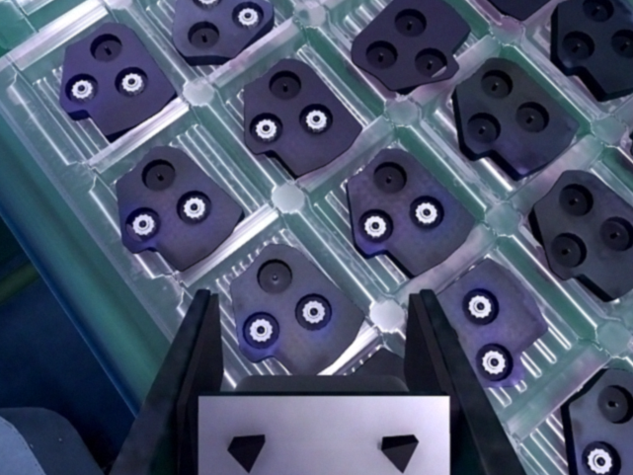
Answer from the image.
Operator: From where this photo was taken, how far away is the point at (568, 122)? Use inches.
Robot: 9.1 inches.
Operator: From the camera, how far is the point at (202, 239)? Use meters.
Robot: 0.219 meters.
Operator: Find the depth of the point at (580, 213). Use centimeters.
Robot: 22.7 centimeters.
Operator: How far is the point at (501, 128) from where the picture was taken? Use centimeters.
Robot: 23.2 centimeters.
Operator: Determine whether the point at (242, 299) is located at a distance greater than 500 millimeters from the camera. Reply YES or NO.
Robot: NO.
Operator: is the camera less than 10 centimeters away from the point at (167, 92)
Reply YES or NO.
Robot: NO.
